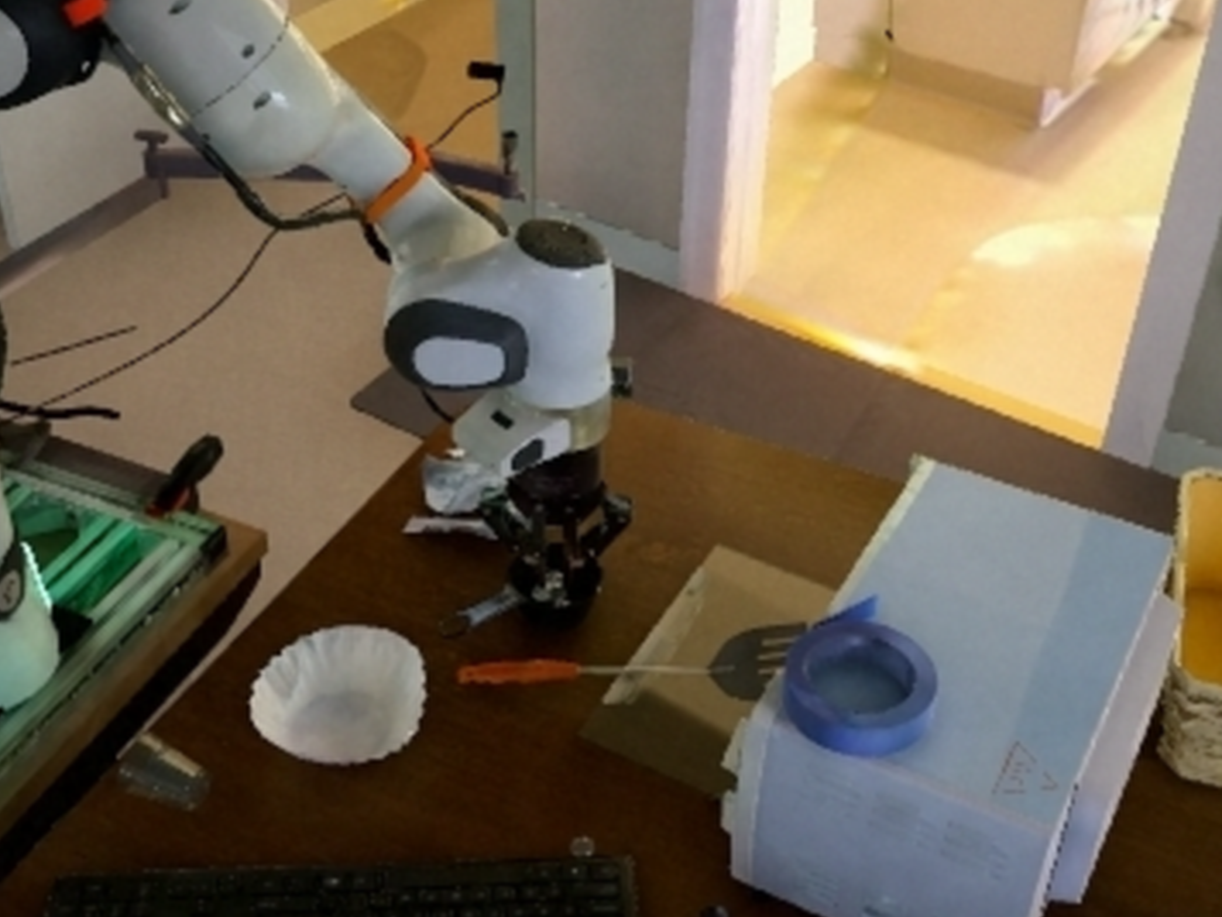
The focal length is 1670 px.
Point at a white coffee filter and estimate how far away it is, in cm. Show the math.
Pixel: (362, 695)
Edge pixels: (254, 695), (425, 695)
Apparent span = 425 - 254 = 171 px
Physical span: about 14.4 cm
Distance from the camera = focal length * physical span / apparent span = 1670 * 14.4 / 171 = 140.6 cm
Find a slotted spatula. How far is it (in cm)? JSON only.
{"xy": [743, 671], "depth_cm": 143.6}
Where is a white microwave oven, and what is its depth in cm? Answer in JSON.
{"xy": [959, 898], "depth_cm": 116.4}
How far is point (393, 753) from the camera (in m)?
1.414
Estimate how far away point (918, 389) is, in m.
3.125
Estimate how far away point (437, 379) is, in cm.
127.1
